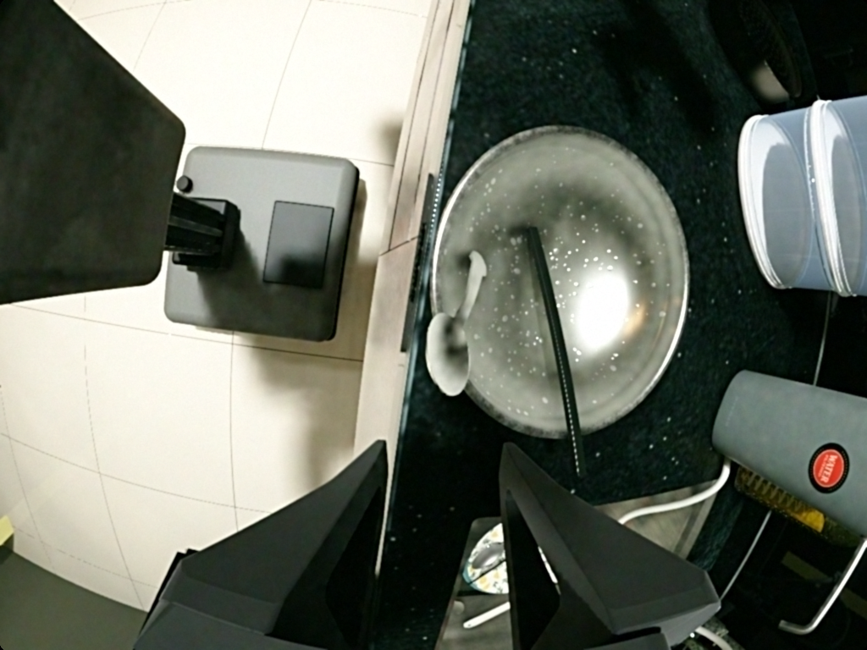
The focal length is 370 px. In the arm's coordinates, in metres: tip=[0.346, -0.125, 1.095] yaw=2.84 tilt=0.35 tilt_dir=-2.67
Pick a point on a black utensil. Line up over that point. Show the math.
Black utensil: at (561, 366)
Spot straight below the gripper: (359, 290)
Offset right in the image ≈ 0.093 m
Offset up in the image ≈ 0.004 m
Image right, in the arm's axes = (cos(yaw), sin(yaw)) = (cos(2.84), sin(2.84)) = (-0.955, 0.297)
Image up, in the arm's axes = (-sin(yaw), cos(yaw)) = (-0.297, -0.955)
Move = offset right · image right + offset up · image up = 0.093 · (-0.955, 0.297) + 0.004 · (-0.297, -0.955) = (-0.090, 0.024) m
Target = tip + move = (0.346, -0.125) + (-0.090, 0.024) = (0.256, -0.101) m
Length of the move = √((-0.090)² + 0.024²) = 0.093 m
Lined up to begin with (within 0.02 m)? 0.093 ≥ 0.02, so no
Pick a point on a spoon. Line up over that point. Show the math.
Spoon: at (450, 356)
Spot straight below the gripper: (359, 290)
Offset right in the image ≈ 0.019 m
Offset up in the image ≈ 0.017 m (measured in the arm's xy plane; from this camera angle, the point appears below the landing spot)
Image right, in the arm's axes = (cos(yaw), sin(yaw)) = (cos(2.84), sin(2.84)) = (-0.955, 0.297)
Image up, in the arm's axes = (-sin(yaw), cos(yaw)) = (-0.297, -0.955)
Move = offset right · image right + offset up · image up = 0.019 · (-0.955, 0.297) + 0.017 · (-0.297, -0.955) = (-0.023, -0.011) m
Target = tip + move = (0.346, -0.125) + (-0.023, -0.011) = (0.323, -0.136) m
Length of the move = √((-0.023)² + (-0.011)²) = 0.025 m
Lined up to begin with (within 0.02 m)? 0.025 ≥ 0.02, so no
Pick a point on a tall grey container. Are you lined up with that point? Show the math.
Tall grey container: at (804, 430)
Spot straight below the gripper: (359, 290)
Offset right in the image ≈ 0.375 m
Offset up in the image ≈ -0.071 m
Image right, in the arm's axes = (cos(yaw), sin(yaw)) = (cos(2.84), sin(2.84)) = (-0.955, 0.297)
Image up, in the arm's axes = (-sin(yaw), cos(yaw)) = (-0.297, -0.955)
Move = offset right · image right + offset up · image up = 0.375 · (-0.955, 0.297) + (-0.071) · (-0.297, -0.955) = (-0.337, 0.179) m
Target = tip + move = (0.346, -0.125) + (-0.337, 0.179) = (0.009, 0.054) m
Length of the move = √((-0.337)² + 0.179²) = 0.382 m
Lined up (within 0.02 m)? 0.382 ≥ 0.02, so no
